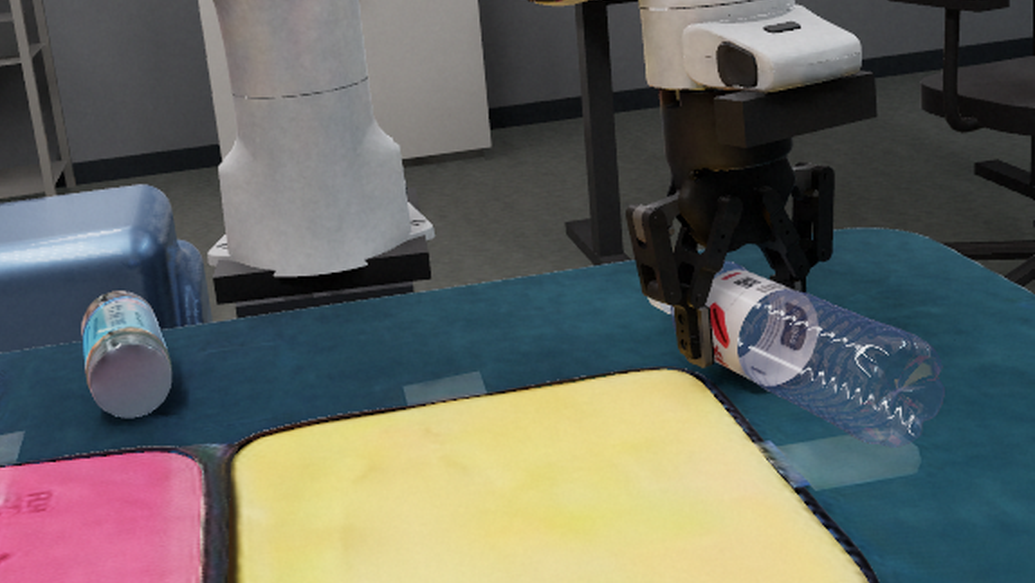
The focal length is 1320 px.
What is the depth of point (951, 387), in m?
0.765
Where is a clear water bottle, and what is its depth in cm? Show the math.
Position in the image: (808, 360)
Endpoints: (710, 317), (939, 408)
Size in the image = √((939 − 710)² + (408 − 317)²) = 246 px
True size ≈ 14.1 cm
Distance from the camera = focal length × true size / size in the image = 1320 × 14.1 / 246 = 75.7 cm
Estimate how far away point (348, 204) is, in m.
1.034
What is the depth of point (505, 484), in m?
0.698
